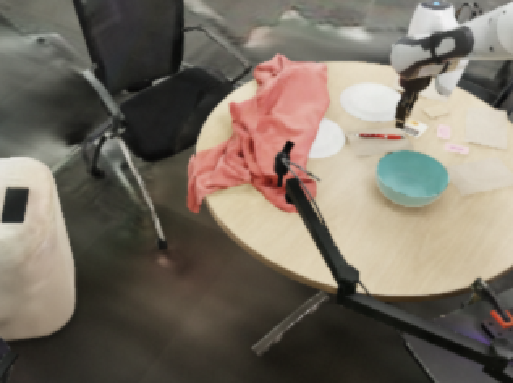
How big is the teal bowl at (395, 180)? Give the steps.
Actual size ≈ 18.6 cm
Opposite edges: (375, 178), (449, 178)
Apparent size = 449 − 375 = 74 px
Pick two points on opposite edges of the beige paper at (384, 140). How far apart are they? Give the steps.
Actual size ≈ 16.5 cm
Opposite edges: (349, 144), (407, 138)
Apparent size = √((407 − 349)² + (144 − 138)²) = 58 px
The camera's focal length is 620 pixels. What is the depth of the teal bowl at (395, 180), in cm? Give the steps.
Distance = focal length × actual size ÷ apparent size = 620 × 18.6 ÷ 74 = 155.8 cm
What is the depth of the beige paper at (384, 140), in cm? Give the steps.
Distance = focal length × actual size ÷ apparent size = 620 × 16.5 ÷ 58 = 176.4 cm
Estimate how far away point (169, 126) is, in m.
2.221
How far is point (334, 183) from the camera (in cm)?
161.5
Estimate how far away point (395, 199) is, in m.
1.509
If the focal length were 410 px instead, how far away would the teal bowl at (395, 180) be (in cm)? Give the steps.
Distance = focal length × actual size ÷ apparent size = 410 × 18.6 ÷ 74 = 103.1 cm
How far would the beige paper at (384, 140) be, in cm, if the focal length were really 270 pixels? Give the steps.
Distance = focal length × actual size ÷ apparent size = 270 × 16.5 ÷ 58 = 76.8 cm
